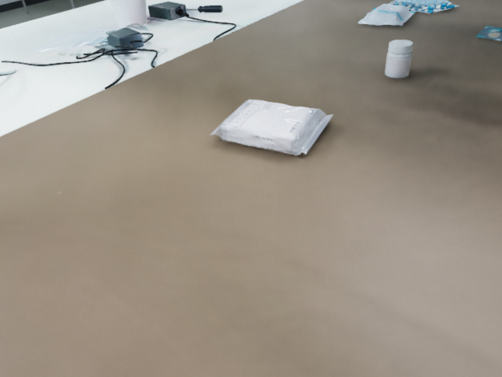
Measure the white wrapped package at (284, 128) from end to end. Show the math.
True size ≈ 11.0 cm
Edges: (225, 119), (319, 134)
Apparent size = √((319 − 225)² + (134 − 119)²) = 95 px
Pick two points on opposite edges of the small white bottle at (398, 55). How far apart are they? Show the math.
True size ≈ 5.6 cm
Edges: (396, 78), (401, 39)
Apparent size = √((401 − 396)² + (78 − 39)²) = 39 px
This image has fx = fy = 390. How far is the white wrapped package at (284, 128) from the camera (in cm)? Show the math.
Depth = focal length × true size / apparent size = 390 × 11.0 / 95 = 45.2 cm
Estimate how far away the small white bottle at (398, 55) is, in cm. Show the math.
Depth = focal length × true size / apparent size = 390 × 5.6 / 39 = 56.0 cm
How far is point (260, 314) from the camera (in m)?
0.270
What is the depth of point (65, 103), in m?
0.625
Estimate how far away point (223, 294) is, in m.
0.287
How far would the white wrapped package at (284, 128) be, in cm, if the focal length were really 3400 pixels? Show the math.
Depth = focal length × true size / apparent size = 3400 × 11.0 / 95 = 393.7 cm
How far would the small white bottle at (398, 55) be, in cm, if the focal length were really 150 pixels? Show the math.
Depth = focal length × true size / apparent size = 150 × 5.6 / 39 = 21.5 cm
